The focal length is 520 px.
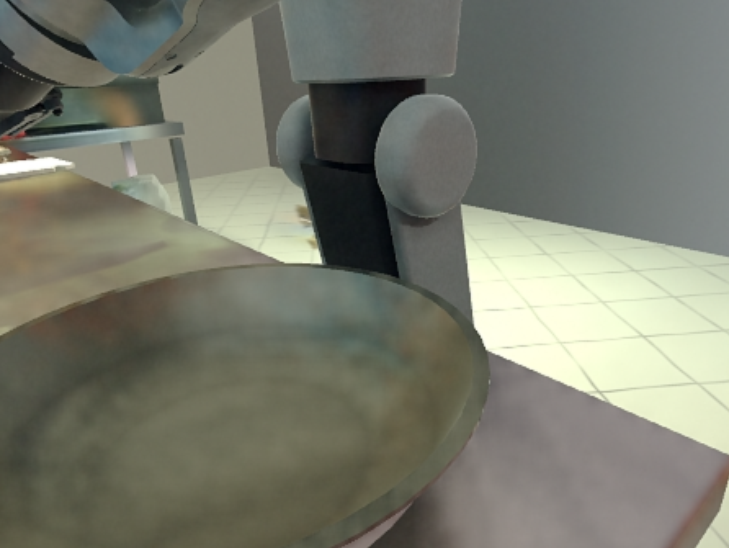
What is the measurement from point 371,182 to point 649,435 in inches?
17.38

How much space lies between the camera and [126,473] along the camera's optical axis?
257 mm

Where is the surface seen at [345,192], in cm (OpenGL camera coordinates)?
(-2.3, 10.4, -68.1)

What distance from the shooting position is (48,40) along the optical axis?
225 mm

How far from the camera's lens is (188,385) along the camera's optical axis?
1.062 feet

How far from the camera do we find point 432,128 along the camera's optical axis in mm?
593

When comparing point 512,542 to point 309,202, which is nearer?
point 512,542

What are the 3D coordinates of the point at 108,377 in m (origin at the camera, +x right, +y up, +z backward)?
(-0.149, -0.061, -0.310)

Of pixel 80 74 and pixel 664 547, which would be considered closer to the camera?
pixel 664 547

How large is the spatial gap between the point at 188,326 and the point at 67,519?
14.0 centimetres

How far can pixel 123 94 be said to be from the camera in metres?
1.921

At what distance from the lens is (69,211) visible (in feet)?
2.635

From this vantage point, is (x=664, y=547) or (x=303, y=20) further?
(x=303, y=20)

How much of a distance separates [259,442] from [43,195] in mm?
851

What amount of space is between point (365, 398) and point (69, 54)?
0.713 feet

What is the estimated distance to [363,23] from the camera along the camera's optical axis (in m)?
0.573

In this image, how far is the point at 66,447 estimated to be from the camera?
0.265m
